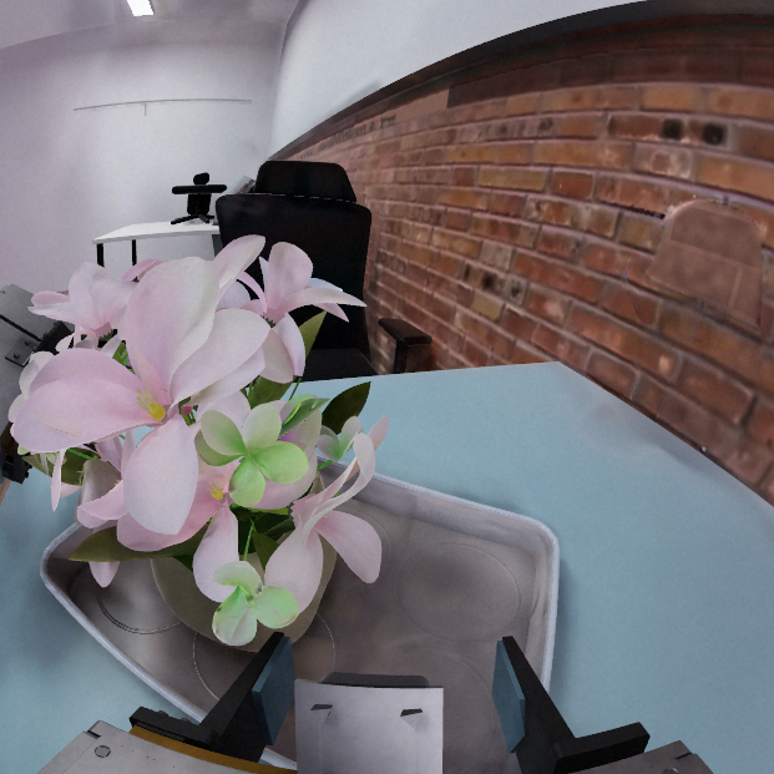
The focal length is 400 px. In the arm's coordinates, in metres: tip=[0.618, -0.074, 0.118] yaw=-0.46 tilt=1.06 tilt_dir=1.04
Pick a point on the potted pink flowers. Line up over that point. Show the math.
Potted pink flowers: at (276, 546)
Going straight down, the gripper lands at: (381, 714)
Gap right in the picture: about -0.050 m
Gap up in the picture: about 0.032 m
Picture right, in the arm's axes = (cos(yaw), sin(yaw)) = (cos(-0.46), sin(-0.46)) = (0.896, -0.444)
Picture up, in the arm's axes = (-sin(yaw), cos(yaw)) = (0.444, 0.896)
Move = gap right * picture right + gap up * picture up = -0.050 * (0.896, -0.444) + 0.032 * (0.444, 0.896) = (-0.031, 0.051) m
Goal = tip + move = (0.618, -0.074) + (-0.031, 0.051) = (0.587, -0.023) m
Distance to move = sqrt((-0.031)^2 + 0.051^2) = 0.060 m
Lined up before moving (within 0.02 m)? 0.060 >= 0.02, so no
